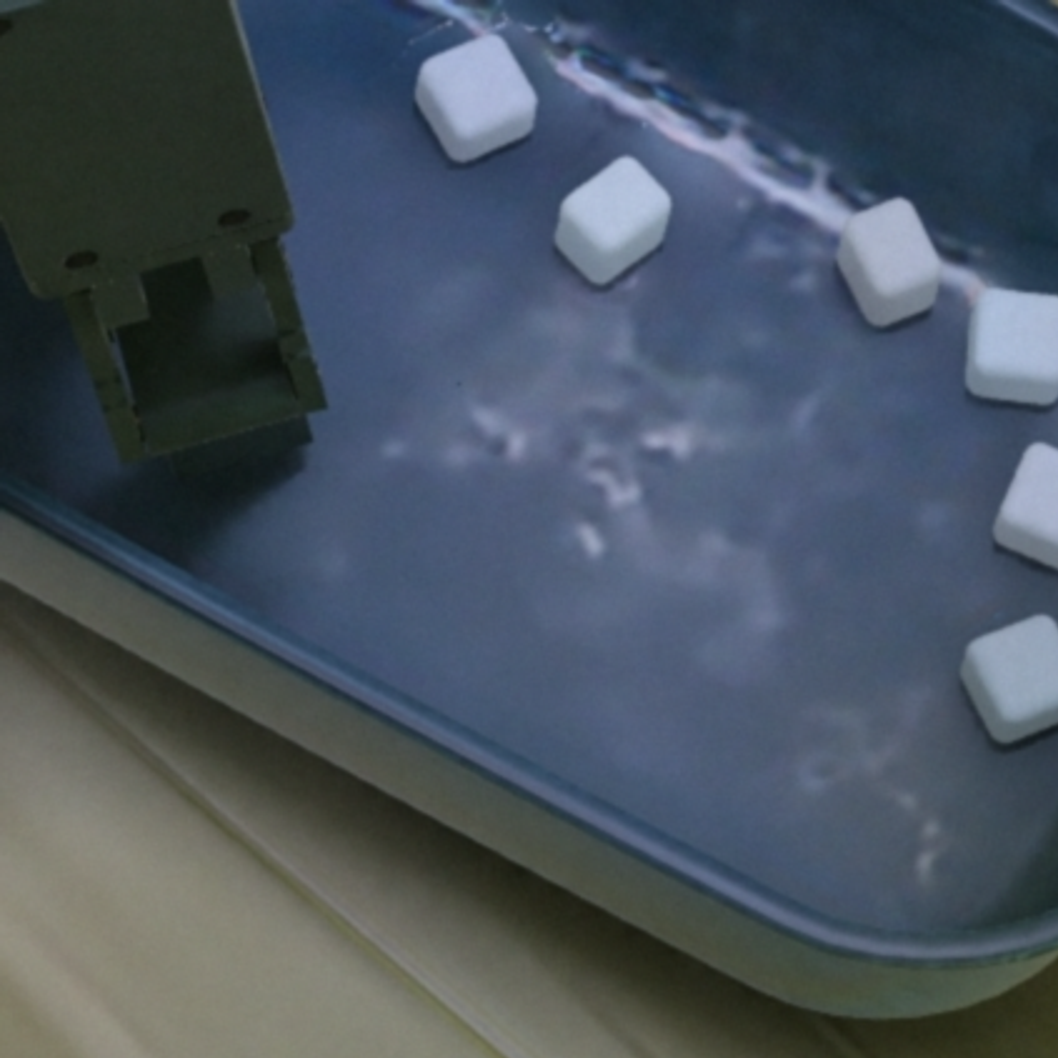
**What's the minimum gripper opening that fits around the sugar cube at [606, 233], in centimeters? A rough figure will do. Digits only.**
2

**I need the actual distance from the white sugar cube at [1049, 486] to the sugar cube at [606, 233], not the on-screen one. Report lengths in centimeters. A rough figure will do. Digits only.**
8

